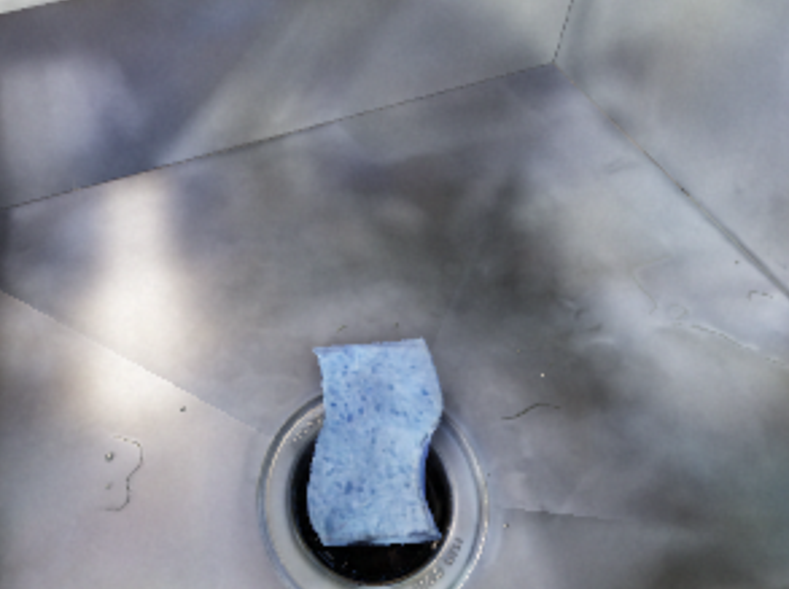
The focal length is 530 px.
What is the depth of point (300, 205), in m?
0.400
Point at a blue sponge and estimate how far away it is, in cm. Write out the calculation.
Pixel: (394, 410)
Endpoints: (373, 542), (377, 344)
Size in pixels = sqrt((377 - 373)^2 + (542 - 344)^2) = 198 px
Real size ≈ 10.2 cm
Depth = focal length * real size / size in pixels = 530 * 10.2 / 198 = 27.3 cm
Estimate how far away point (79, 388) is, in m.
0.327
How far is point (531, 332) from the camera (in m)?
0.330
